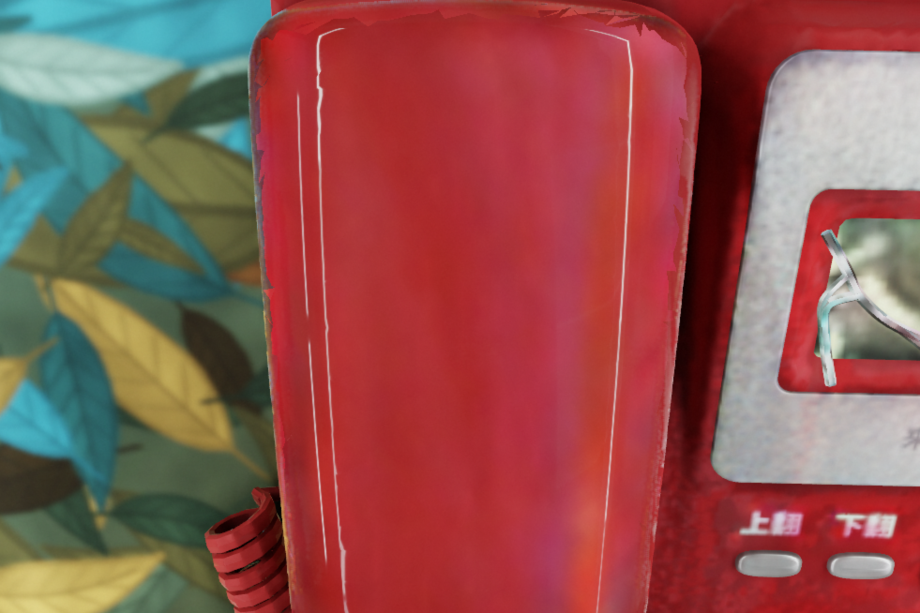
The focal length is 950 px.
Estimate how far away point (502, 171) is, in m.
0.10
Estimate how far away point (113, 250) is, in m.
0.19
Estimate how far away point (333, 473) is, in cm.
10.5
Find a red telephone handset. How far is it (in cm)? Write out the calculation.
Pixel: (522, 308)
Edges: (266, 340), (677, 340)
Span in pixels = 677 - 266 = 411 px
True span ~ 4.6 cm
Depth = focal length * true span / span in pixels = 950 * 4.6 / 411 = 10.6 cm
